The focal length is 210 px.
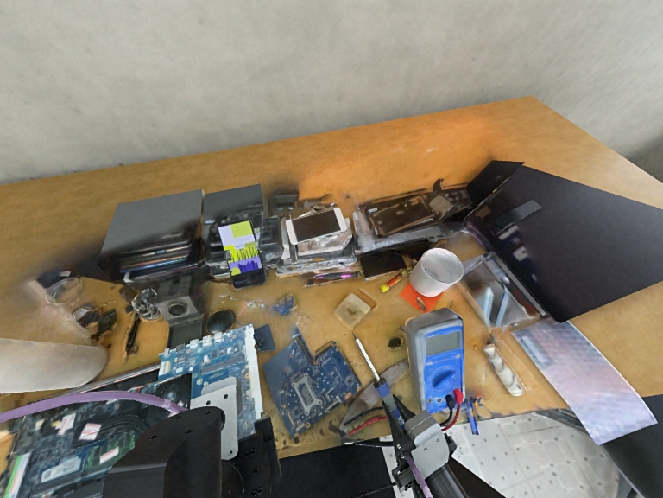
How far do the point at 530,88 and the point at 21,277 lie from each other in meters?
1.916

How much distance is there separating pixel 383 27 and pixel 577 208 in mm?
772

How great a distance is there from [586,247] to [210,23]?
1.115m

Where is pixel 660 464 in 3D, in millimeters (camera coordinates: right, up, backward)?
(983, -643, -615)

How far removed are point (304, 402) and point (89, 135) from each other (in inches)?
40.13

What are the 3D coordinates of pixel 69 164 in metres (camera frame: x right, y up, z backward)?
(-0.916, 0.294, -0.720)

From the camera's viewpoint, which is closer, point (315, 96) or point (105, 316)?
point (105, 316)

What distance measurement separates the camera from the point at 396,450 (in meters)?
0.308

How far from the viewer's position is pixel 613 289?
46.3 cm

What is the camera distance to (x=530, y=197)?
23.58 inches

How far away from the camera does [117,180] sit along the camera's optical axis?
27.64 inches

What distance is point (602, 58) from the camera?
89.7 centimetres

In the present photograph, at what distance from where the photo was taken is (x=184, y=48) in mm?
559

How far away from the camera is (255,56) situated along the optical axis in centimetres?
60.9

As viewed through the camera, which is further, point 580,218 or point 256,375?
point 580,218

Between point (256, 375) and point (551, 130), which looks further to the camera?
point (551, 130)

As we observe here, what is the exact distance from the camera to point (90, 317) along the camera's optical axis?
0.462 metres
